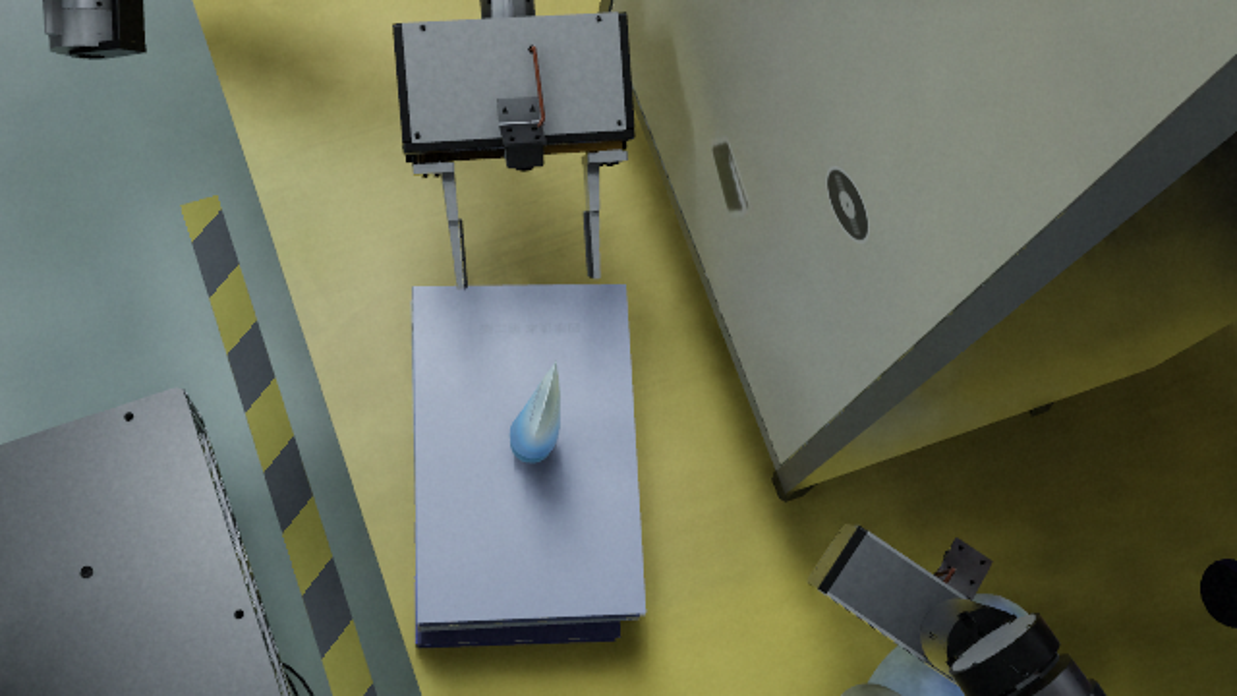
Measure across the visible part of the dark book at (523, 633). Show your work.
Actual size ≈ 15.2 cm
Endpoints: (415, 636), (620, 632)
Size in the image = √((620 - 415)² + (636 - 632)²) = 205 px
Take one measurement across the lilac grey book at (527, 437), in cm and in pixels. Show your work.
Actual size ≈ 24.9 cm
Endpoints: (525, 286), (530, 622)
Size in the image = √((530 - 525)² + (622 - 286)²) = 336 px
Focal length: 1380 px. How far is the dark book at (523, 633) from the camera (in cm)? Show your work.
Distance from the camera = focal length · actual size / size in the image = 1380 · 15.2 / 205 = 102.3 cm
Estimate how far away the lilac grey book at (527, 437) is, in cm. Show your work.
Distance from the camera = focal length · actual size / size in the image = 1380 · 24.9 / 336 = 102.3 cm
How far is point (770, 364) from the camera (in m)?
0.94
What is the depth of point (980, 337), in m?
0.64
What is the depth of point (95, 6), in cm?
102.4
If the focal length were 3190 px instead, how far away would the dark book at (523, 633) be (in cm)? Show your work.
Distance from the camera = focal length · actual size / size in the image = 3190 · 15.2 / 205 = 236.5 cm
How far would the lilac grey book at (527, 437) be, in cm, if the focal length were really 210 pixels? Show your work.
Distance from the camera = focal length · actual size / size in the image = 210 · 24.9 / 336 = 15.6 cm
